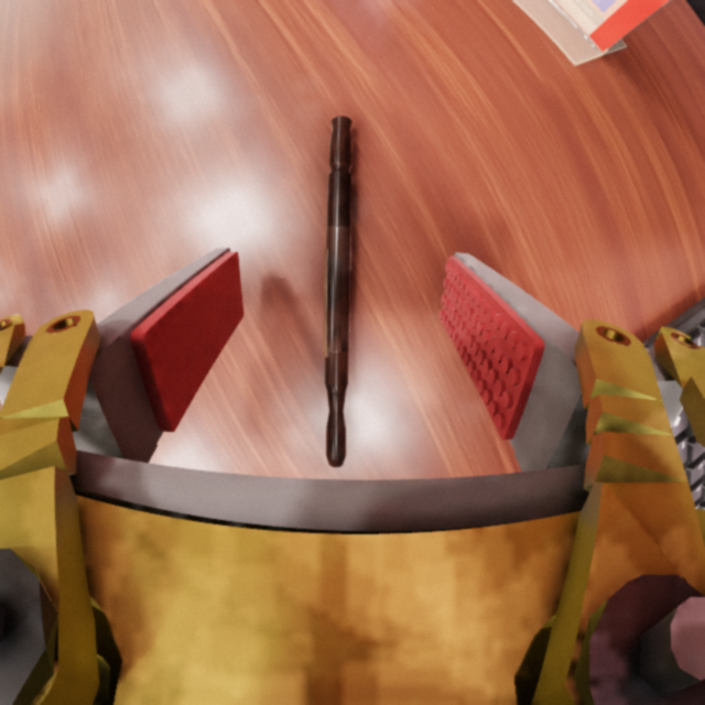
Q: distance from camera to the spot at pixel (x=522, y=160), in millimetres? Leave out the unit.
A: 120
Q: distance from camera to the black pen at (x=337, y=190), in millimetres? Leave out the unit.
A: 113
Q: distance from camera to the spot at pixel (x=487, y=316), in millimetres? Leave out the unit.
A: 69
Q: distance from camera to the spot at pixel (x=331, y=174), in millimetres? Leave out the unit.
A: 113
